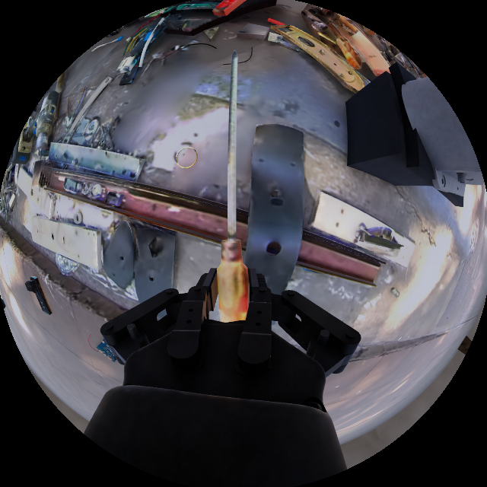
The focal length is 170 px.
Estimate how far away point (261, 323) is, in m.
0.071
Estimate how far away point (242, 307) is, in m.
0.140
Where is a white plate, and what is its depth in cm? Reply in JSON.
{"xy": [356, 230], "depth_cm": 25.5}
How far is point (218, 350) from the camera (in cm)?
6.1
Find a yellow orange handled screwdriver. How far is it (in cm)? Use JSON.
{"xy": [232, 257], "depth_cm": 13.3}
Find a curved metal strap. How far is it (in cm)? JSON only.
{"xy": [274, 160], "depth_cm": 23.1}
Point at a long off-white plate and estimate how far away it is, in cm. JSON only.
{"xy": [87, 239], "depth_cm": 24.5}
